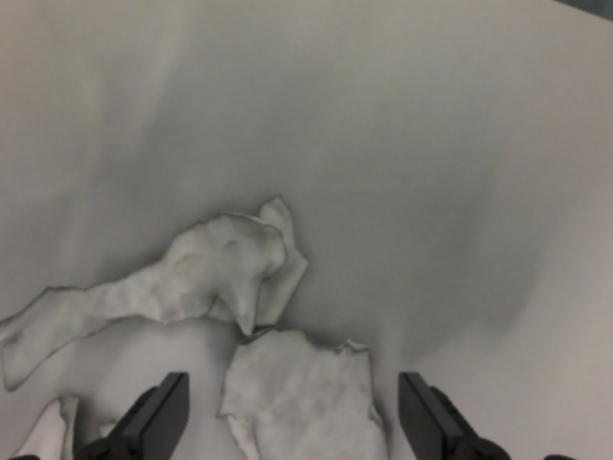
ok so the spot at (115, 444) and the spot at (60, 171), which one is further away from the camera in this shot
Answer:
The spot at (60, 171)
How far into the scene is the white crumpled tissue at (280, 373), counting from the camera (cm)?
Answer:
14.3 cm
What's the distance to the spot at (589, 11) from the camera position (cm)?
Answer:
88.2 cm
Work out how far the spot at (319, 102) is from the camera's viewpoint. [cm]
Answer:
14.6 cm
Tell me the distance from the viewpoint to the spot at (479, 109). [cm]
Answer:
14.9 cm
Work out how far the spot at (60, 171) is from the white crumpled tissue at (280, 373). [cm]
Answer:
14.3 cm
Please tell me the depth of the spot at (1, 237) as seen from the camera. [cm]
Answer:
14.6 cm
